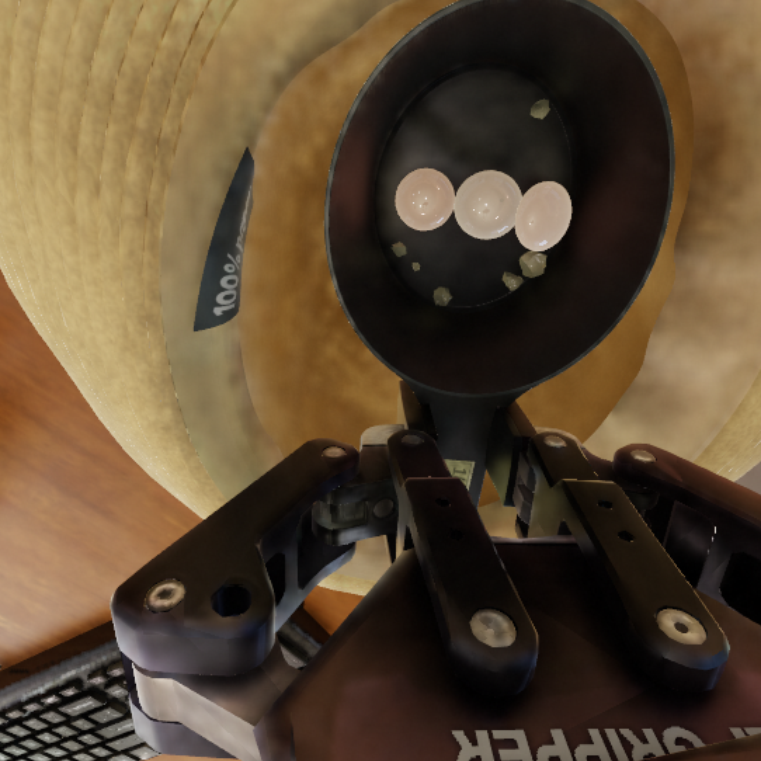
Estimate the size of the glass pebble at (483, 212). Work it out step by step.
True span ≈ 1.9 cm
Opposite edges: (477, 238), (495, 171)
Span in the image = √((495 - 477)² + (238 - 171)²) = 69 px
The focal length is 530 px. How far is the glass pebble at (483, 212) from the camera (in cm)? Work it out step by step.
Depth = focal length · true span / span in the image = 530 · 1.9 / 69 = 14.6 cm
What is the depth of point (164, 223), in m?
0.126
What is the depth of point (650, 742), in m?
0.062
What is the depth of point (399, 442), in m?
0.122
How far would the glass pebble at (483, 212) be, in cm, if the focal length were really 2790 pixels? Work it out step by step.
Depth = focal length · true span / span in the image = 2790 · 1.9 / 69 = 76.8 cm
